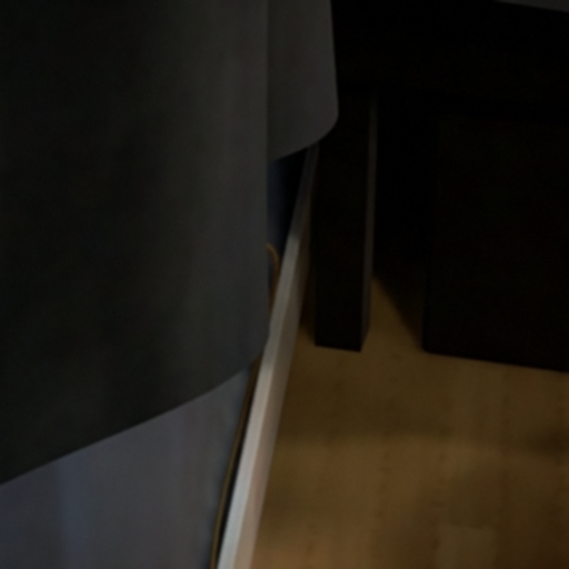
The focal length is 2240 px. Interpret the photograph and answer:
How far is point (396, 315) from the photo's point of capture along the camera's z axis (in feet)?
7.85

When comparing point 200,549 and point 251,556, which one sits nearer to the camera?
point 200,549

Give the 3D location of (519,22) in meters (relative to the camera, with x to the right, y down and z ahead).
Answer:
(0.218, -0.243, 2.080)

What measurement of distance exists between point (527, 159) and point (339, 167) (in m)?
0.19

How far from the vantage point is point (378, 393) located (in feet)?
7.44

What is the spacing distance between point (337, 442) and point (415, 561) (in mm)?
193

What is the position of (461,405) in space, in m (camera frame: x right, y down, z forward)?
(0.179, 0.121, 2.254)

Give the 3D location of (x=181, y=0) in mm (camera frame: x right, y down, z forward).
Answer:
(-31, -87, 682)

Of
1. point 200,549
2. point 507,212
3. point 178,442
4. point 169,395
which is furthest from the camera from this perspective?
point 507,212

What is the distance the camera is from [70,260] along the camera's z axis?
2.289ft

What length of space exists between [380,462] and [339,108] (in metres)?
0.35

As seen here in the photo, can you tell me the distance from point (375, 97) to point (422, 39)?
0.11 m

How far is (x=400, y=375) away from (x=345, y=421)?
0.10 m

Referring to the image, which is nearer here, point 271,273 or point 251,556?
point 251,556

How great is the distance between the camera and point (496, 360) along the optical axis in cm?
230.8

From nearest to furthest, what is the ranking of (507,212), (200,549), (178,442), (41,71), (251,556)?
(41,71)
(178,442)
(200,549)
(251,556)
(507,212)

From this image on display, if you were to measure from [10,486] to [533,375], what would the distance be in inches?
50.27

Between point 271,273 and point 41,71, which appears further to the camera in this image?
point 271,273

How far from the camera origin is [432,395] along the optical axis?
2.27 metres

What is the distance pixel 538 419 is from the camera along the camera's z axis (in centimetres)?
223.5

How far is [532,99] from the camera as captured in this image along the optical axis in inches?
83.39

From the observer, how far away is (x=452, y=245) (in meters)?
2.25

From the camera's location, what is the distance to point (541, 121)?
7.058 ft
